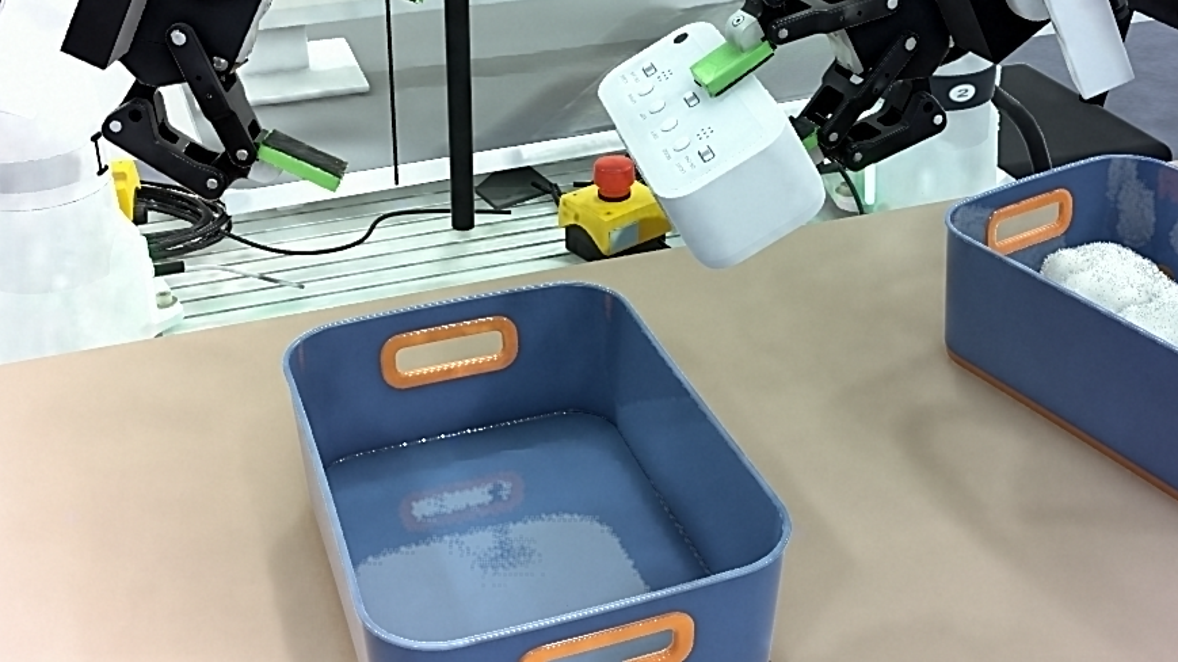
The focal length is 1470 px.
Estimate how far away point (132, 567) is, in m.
0.791
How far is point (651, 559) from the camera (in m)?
0.773
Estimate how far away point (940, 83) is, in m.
1.362
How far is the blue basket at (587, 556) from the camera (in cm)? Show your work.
Actual size ~ 21.8 cm
Opposite edges: (305, 471), (757, 471)
Size in pixels = 757 - 305 = 452 px
Distance = focal length * actual size / size in pixels = 1470 * 21.8 / 452 = 70.9 cm
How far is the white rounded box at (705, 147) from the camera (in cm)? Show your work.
Actual size ~ 6.8 cm
Opposite edges: (646, 183), (778, 104)
Size in pixels = sqrt((778 - 646)**2 + (183 - 104)**2) = 154 px
Distance = focal length * actual size / size in pixels = 1470 * 6.8 / 154 = 64.9 cm
